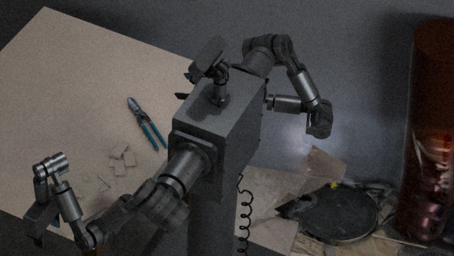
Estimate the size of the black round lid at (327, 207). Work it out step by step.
Physical size ≈ 32.9 cm
Opposite edges: (306, 191), (365, 236)
Apparent size = √((365 − 306)² + (236 − 191)²) = 74 px
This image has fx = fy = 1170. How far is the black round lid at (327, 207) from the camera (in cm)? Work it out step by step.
Distance = focal length × physical size ÷ apparent size = 1170 × 32.9 ÷ 74 = 520.2 cm
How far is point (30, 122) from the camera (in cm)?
413.2
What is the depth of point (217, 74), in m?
3.361
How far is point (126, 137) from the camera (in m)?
4.109
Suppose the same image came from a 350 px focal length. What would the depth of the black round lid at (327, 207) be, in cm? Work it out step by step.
Distance = focal length × physical size ÷ apparent size = 350 × 32.9 ÷ 74 = 155.6 cm
